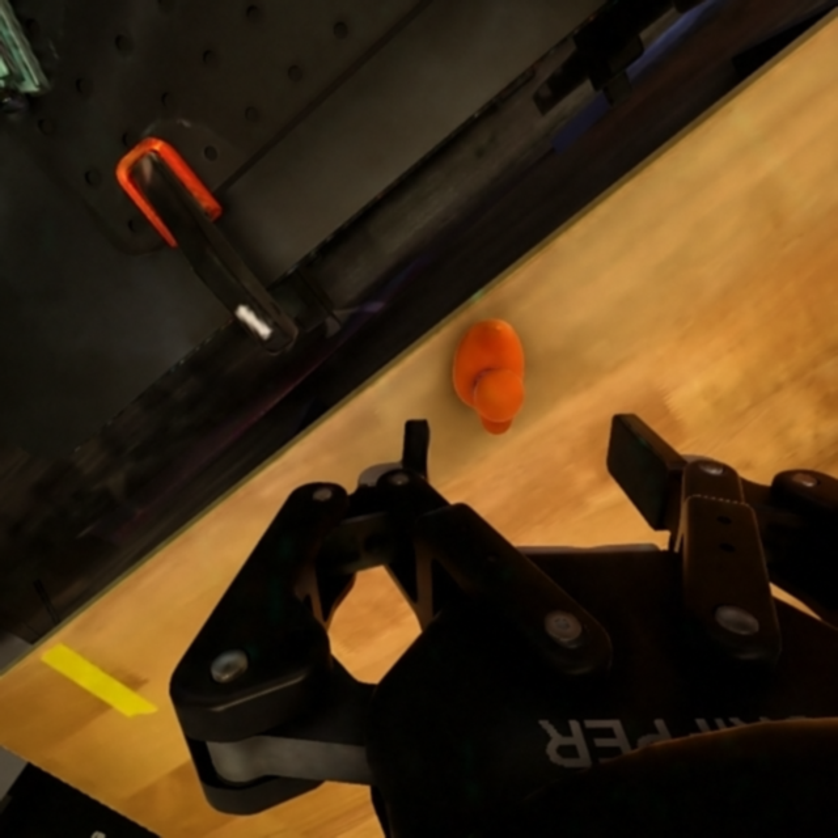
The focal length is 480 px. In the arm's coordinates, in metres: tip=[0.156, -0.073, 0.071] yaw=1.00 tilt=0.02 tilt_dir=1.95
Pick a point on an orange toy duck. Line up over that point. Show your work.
Orange toy duck: at (498, 351)
Spot straight below the gripper: (494, 391)
Offset right in the picture: about 0.005 m
Offset up in the picture: about 0.012 m
Picture right, in the arm's axes = (cos(yaw), sin(yaw)) = (cos(1.00), sin(1.00)) = (0.540, 0.841)
Picture up, in the arm's axes = (-sin(yaw), cos(yaw)) = (-0.841, 0.540)
Move = offset right * picture right + offset up * picture up = 0.005 * (0.540, 0.841) + 0.012 * (-0.841, 0.540) = (-0.007, 0.011) m
Goal = tip + move = (0.156, -0.073) + (-0.007, 0.011) = (0.149, -0.062) m
Distance to move = sqrt((-0.007)^2 + 0.011^2) = 0.013 m
Lined up before the move (within 0.02 m)? 0.013 < 0.02, so yes
